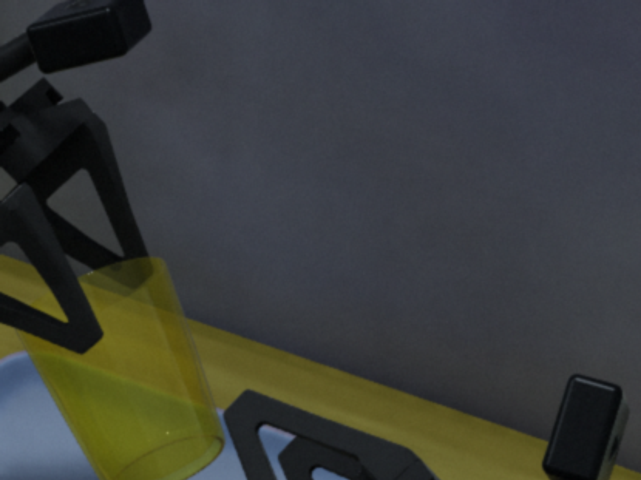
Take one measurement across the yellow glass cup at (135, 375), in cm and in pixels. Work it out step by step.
True size ≈ 6.8 cm
Edges: (61, 413), (195, 346)
Size in the image = √((195 - 61)² + (413 - 346)²) = 150 px
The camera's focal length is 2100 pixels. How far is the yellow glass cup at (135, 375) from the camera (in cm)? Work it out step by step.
Distance = focal length · true size / size in the image = 2100 · 6.8 / 150 = 95.2 cm
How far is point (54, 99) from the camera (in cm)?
97.8
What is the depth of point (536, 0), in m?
1.007
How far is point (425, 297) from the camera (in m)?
1.164
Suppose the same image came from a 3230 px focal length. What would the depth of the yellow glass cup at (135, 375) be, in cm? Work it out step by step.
Distance = focal length · true size / size in the image = 3230 · 6.8 / 150 = 146.4 cm
